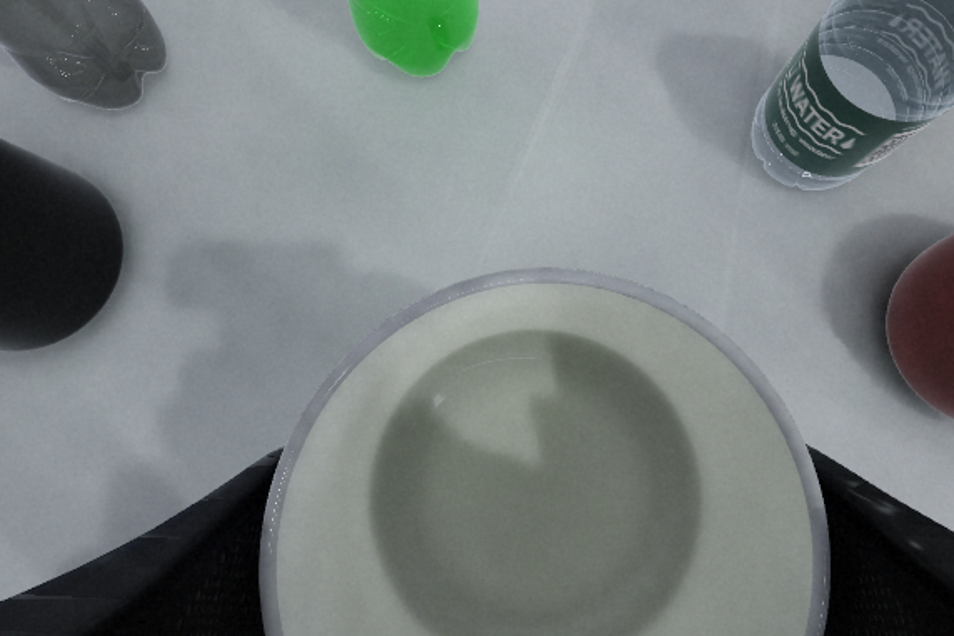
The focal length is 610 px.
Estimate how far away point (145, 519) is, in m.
0.28
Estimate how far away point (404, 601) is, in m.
0.15
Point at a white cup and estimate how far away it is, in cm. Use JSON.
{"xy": [546, 453], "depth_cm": 17.2}
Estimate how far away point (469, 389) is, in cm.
17.5
